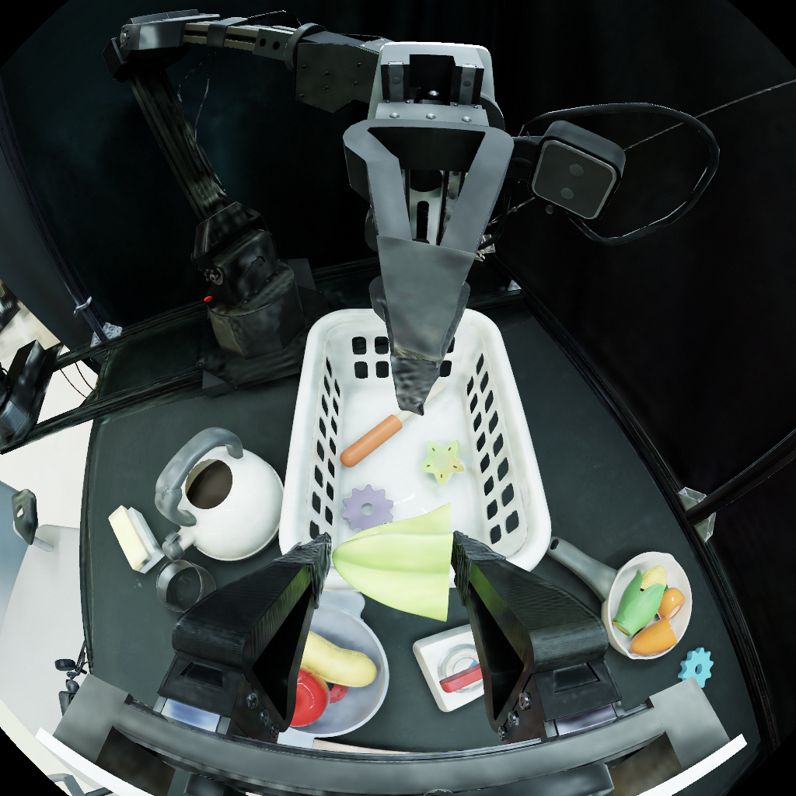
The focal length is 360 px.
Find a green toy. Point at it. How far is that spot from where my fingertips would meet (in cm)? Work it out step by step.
Where the fingertips would meet: at (391, 540), depth ≈ 13.8 cm
Green toy: at (440, 453), depth ≈ 35.4 cm
Ahead = object depth - fingertip depth = 35.4 - 13.8 = 21.6 cm
Right of the fingertips ≈ 4.6 cm
Down from the fingertips ≈ -0.3 cm
Straight-line distance = √(ahead² + right² + down²) = √(21.6² + 4.6² + (-0.3)²) = 22.1 cm
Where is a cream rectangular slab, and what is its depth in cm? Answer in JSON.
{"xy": [119, 519], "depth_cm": 29.7}
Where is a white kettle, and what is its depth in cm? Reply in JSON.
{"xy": [191, 493], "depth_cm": 35.2}
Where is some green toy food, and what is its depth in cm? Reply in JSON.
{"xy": [379, 562], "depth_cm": 12.2}
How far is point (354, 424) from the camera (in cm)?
41.4
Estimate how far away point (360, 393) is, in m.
0.442
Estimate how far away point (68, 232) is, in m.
0.341
